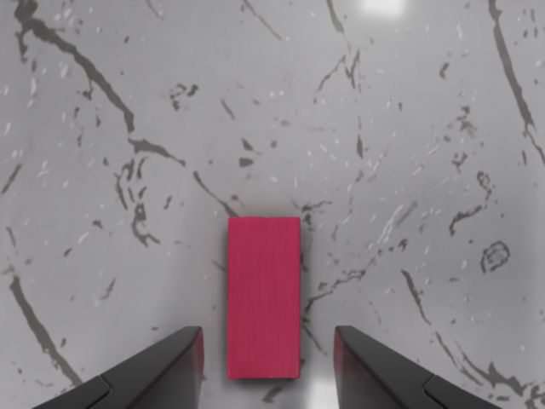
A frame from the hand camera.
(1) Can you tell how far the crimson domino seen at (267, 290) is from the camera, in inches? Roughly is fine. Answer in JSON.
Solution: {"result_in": 6}
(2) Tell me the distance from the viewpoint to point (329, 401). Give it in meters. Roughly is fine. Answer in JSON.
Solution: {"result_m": 0.15}
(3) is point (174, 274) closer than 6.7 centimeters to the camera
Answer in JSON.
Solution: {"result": false}
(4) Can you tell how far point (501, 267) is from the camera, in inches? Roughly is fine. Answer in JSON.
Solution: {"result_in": 6}
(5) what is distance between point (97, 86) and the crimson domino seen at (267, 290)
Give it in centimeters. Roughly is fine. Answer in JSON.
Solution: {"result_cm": 7}
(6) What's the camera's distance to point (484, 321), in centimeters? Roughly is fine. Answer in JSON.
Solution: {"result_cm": 16}
